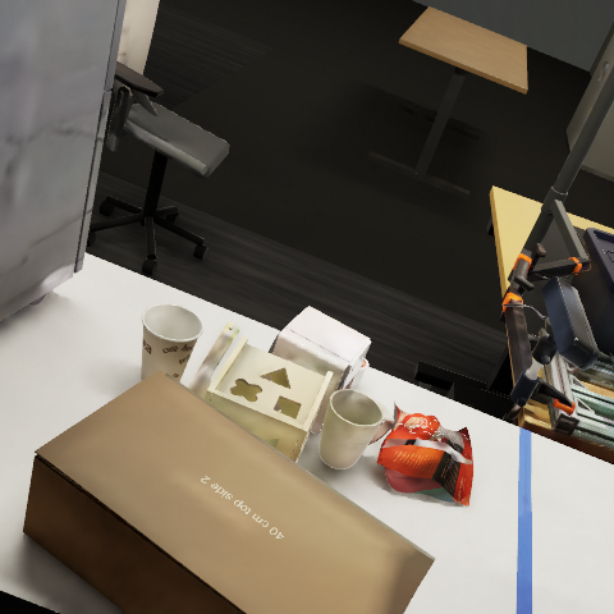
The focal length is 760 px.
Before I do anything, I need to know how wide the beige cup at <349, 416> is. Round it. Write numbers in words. Twelve centimetres
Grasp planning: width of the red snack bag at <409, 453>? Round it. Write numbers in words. Eleven centimetres
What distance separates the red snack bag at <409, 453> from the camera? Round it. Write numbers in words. One hundred fourteen centimetres
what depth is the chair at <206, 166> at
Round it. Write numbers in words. Two hundred fifty-three centimetres
